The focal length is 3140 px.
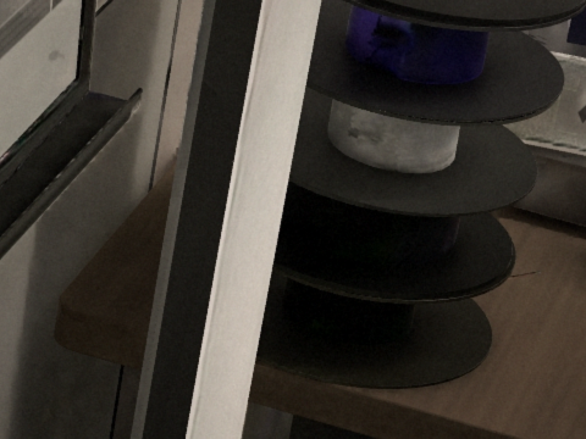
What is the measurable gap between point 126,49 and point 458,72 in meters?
0.269

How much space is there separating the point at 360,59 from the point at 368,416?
23.7 centimetres

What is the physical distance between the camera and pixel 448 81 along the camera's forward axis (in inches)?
79.43

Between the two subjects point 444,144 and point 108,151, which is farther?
point 108,151

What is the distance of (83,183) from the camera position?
7.061 feet

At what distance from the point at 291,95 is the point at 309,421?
1148mm

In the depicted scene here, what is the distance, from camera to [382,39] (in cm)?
200.9

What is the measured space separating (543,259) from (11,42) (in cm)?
62.1

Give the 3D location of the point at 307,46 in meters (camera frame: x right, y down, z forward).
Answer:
(0.005, -0.056, 1.011)

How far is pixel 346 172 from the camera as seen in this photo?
204.1 cm

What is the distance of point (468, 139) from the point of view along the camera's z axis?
2122 millimetres

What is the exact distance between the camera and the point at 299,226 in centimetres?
208.3

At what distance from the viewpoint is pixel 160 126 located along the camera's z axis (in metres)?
2.329

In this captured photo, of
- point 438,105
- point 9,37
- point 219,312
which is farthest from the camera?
point 438,105

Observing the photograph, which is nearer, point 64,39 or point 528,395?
point 64,39

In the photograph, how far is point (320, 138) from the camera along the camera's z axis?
208.3 centimetres

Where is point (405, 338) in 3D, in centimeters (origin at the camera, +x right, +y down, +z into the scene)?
(7.7, 8.1, 213.6)

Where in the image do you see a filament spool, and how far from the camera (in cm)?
[431, 73], 201.1 cm
